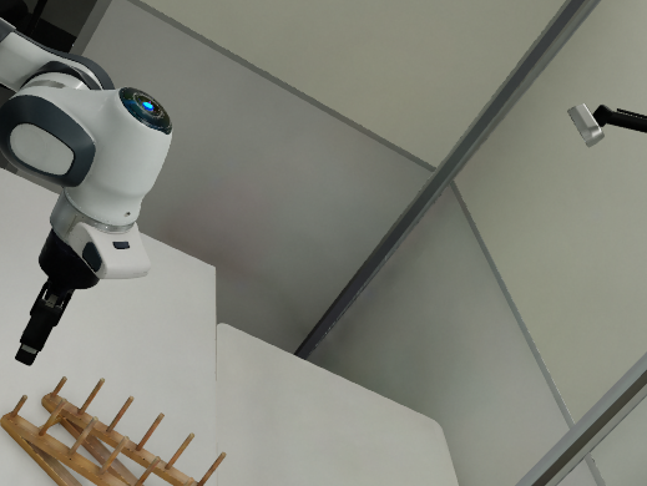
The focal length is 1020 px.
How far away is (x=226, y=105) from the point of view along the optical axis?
8.650ft

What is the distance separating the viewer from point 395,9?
2535mm

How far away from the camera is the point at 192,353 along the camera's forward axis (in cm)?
200.5

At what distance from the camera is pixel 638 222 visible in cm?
205.5

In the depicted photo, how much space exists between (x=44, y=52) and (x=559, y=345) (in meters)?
1.317

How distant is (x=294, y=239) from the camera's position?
9.380 ft

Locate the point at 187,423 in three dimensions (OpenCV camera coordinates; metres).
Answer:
(-0.245, 0.323, 1.829)

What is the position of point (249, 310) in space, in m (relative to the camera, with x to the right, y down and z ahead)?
(-0.217, 0.197, 2.973)

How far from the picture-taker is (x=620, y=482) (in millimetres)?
1835

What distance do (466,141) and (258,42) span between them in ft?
2.034

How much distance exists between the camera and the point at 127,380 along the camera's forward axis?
1.824 m

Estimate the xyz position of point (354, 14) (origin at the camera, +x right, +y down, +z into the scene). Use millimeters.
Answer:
(76, -571, 2535)

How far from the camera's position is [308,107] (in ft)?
8.713

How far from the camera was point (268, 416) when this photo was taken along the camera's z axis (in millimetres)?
1987
